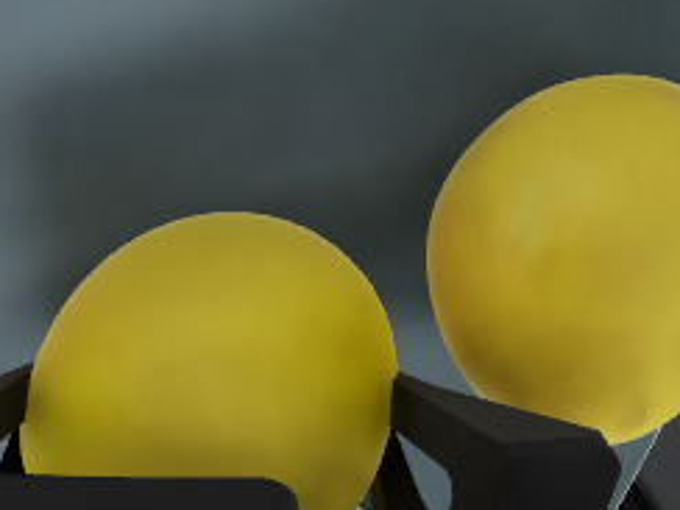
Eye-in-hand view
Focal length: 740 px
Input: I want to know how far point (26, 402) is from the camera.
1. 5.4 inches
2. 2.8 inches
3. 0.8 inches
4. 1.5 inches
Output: 1. 5.4 inches
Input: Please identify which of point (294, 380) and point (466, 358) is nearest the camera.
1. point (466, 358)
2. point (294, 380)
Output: 2. point (294, 380)
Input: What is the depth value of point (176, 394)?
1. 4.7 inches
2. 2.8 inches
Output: 1. 4.7 inches
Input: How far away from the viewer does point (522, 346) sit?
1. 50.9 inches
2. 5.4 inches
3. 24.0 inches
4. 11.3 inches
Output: 2. 5.4 inches
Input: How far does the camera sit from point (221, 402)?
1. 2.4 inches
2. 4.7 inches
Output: 2. 4.7 inches
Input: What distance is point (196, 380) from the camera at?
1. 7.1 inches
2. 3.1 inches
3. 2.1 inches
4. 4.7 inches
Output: 4. 4.7 inches
